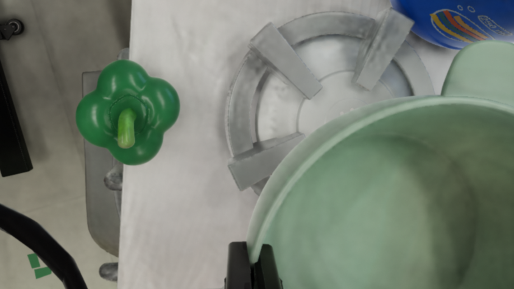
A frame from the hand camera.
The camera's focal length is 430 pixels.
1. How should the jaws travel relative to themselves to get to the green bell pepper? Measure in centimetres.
4.9 to the left / 4.2 up / 6.1 forward
